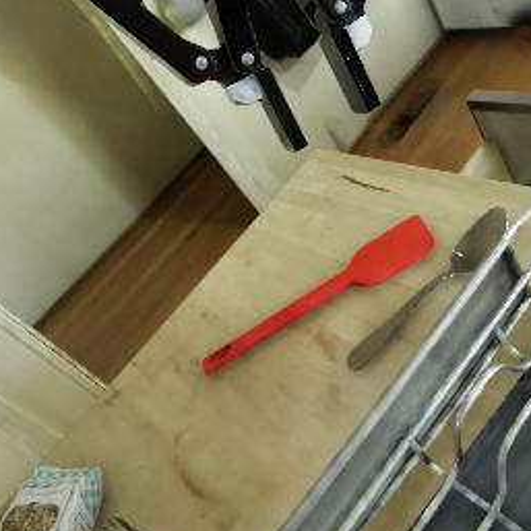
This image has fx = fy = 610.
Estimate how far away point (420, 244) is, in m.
0.575
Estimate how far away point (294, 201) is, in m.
0.742
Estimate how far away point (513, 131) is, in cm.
75.0
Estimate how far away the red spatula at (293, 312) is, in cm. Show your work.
Real size ≈ 25.8 cm
Edges: (204, 369), (428, 229)
Size in pixels = √((428 - 204)² + (369 - 229)²) = 264 px
Depth = focal length · real size / size in pixels = 610 · 25.8 / 264 = 59.6 cm
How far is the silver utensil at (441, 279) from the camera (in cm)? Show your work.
Real size ≈ 18.7 cm
Edges: (353, 371), (506, 213)
Size in pixels = √((506 - 353)² + (371 - 213)²) = 220 px
Depth = focal length · real size / size in pixels = 610 · 18.7 / 220 = 51.9 cm
